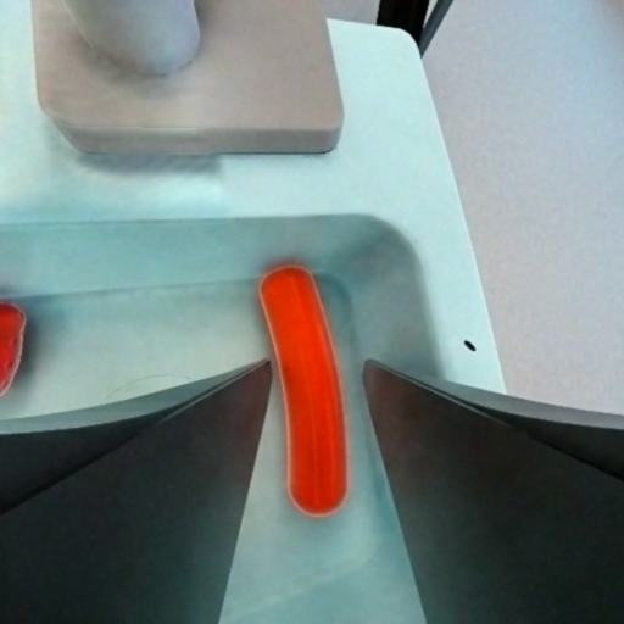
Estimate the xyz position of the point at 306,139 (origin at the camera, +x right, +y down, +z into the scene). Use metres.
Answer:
(-0.002, -0.052, 0.070)

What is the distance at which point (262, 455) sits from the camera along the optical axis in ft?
0.380

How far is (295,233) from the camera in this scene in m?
0.083

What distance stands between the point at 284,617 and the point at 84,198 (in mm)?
172

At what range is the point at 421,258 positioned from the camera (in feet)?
0.263

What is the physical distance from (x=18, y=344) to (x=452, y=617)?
0.512 ft

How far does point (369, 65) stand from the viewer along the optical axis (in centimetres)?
8.4

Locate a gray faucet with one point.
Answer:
[248, 48]

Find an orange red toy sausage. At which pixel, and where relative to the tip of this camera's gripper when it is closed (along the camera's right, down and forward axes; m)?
(308,488), offset (-0.004, 0.046, -0.008)

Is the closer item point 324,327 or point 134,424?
point 134,424

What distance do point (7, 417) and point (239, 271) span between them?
11.4 cm

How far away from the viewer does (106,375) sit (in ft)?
0.352

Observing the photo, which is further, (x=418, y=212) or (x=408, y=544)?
(x=418, y=212)

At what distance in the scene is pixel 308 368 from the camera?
0.098 meters

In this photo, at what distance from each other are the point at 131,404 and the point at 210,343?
3.31 inches

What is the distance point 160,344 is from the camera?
0.113 metres

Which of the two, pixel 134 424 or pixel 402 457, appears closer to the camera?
pixel 134 424

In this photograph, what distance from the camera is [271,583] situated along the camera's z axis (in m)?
0.110

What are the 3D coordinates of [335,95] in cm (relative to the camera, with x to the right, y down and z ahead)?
(0.7, -6.5, 7.1)
